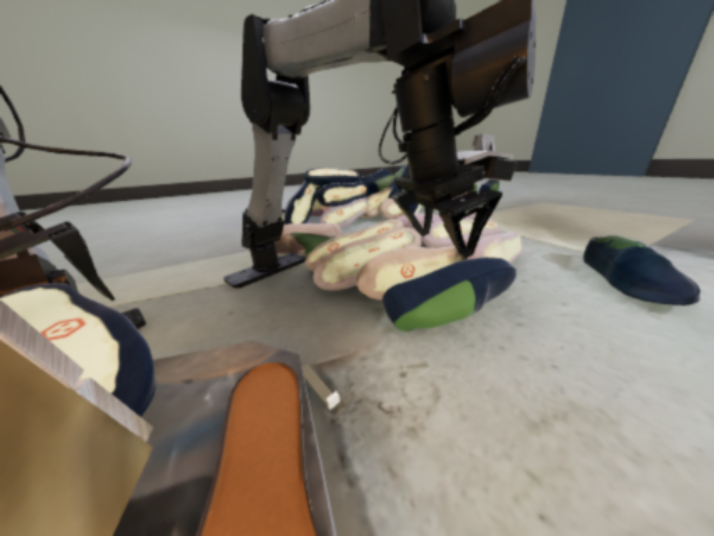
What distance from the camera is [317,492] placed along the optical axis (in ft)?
0.51

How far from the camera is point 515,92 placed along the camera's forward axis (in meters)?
0.21

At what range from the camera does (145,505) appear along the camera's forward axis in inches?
6.12

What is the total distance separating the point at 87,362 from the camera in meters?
0.18

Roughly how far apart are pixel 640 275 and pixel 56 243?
0.80 metres

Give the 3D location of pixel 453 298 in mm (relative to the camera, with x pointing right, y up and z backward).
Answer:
(149, -46, -373)

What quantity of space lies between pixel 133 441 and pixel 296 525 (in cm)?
10.0

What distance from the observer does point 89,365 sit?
0.18 metres

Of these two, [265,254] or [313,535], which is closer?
[313,535]

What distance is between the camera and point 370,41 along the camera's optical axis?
0.25 meters

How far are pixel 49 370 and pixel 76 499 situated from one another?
0.170 feet

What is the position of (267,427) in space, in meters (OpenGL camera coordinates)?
(-0.068, -0.121, -0.184)

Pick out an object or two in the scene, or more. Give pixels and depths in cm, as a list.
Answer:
- small rectangular bar (321, 390): 28.6 cm
- navy shoe (610, 260): 48.5 cm
- brown shoe sole (257, 486): 15.4 cm

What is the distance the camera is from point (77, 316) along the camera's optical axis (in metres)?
0.22

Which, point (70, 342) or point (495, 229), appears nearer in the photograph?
point (70, 342)

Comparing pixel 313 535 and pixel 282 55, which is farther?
pixel 282 55

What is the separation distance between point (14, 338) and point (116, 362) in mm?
134

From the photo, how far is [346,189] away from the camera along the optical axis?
97.0cm
